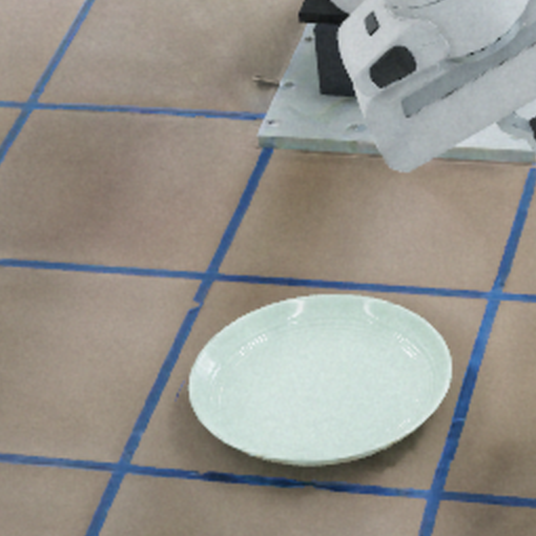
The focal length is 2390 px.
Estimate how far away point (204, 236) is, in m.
2.000
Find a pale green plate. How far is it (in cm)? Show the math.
Pixel: (253, 396)
Endpoints: (189, 380), (449, 380)
Size in pixels = 449 - 189 = 260 px
Physical size: about 19.7 cm
Depth = focal length * physical size / size in pixels = 2390 * 19.7 / 260 = 181.1 cm
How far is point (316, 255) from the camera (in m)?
1.969
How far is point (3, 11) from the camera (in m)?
2.324
